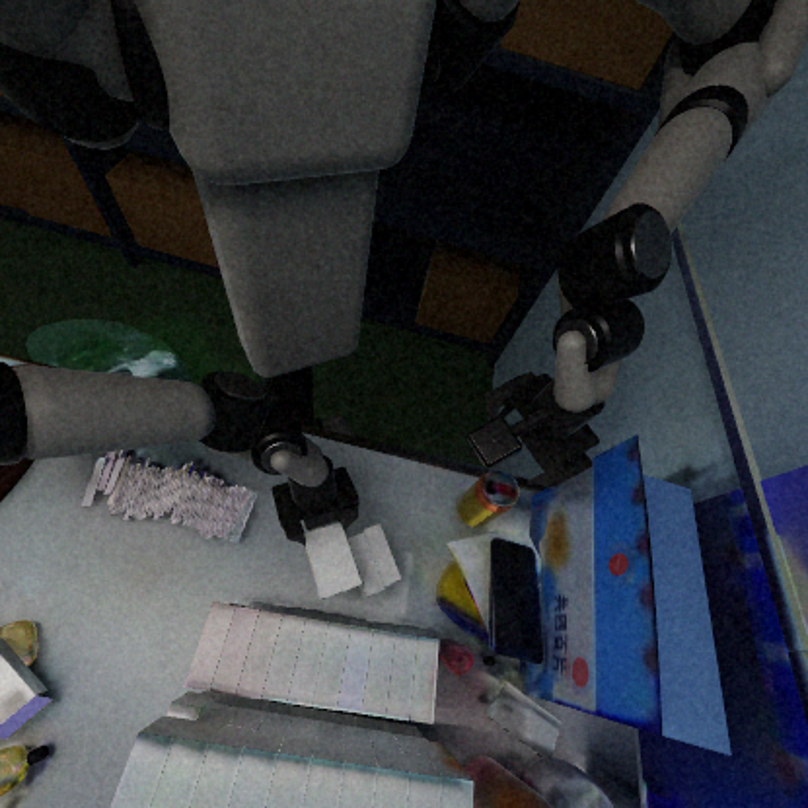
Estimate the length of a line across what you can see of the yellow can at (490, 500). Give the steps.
Real size ≈ 6.4 cm
Edges: (473, 483), (503, 513)
Size in the image = √((503 − 473)² + (513 − 483)²) = 42 px
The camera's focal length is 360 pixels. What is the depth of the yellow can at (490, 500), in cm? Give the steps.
Distance from the camera = focal length × real size ÷ size in the image = 360 × 6.4 ÷ 42 = 54.9 cm
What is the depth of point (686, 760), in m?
0.473
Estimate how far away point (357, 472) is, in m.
0.662
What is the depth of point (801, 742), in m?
0.370
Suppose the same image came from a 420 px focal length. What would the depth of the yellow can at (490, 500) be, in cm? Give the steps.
Distance from the camera = focal length × real size ÷ size in the image = 420 × 6.4 ÷ 42 = 64.0 cm
